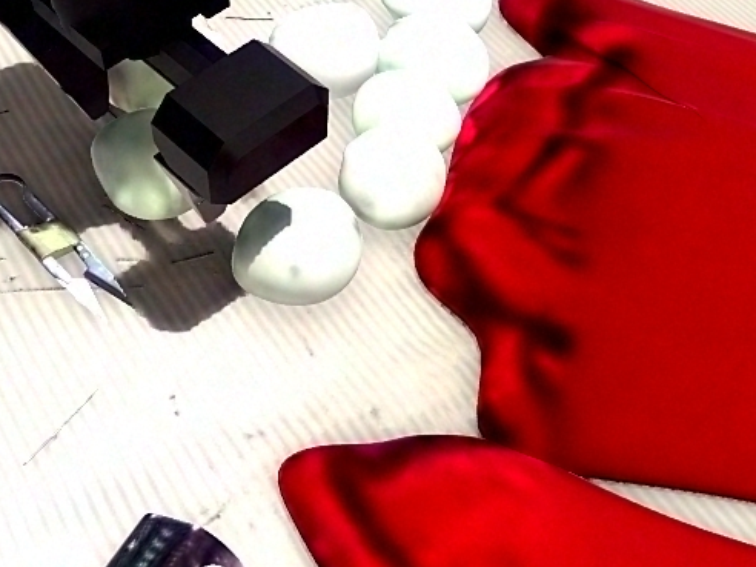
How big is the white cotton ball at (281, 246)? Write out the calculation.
True size ~ 5.9 cm
Opposite edges: (233, 246), (362, 246)
Size in pixels = 362 - 233 = 129 px
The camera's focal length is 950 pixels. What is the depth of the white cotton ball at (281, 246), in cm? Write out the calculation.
Distance = focal length * true size / size in pixels = 950 * 5.9 / 129 = 43.4 cm
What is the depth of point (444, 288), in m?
0.462
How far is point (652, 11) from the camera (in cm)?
60.7
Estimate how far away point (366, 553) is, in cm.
36.9
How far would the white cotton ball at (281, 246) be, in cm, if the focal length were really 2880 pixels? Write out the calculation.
Distance = focal length * true size / size in pixels = 2880 * 5.9 / 129 = 131.7 cm
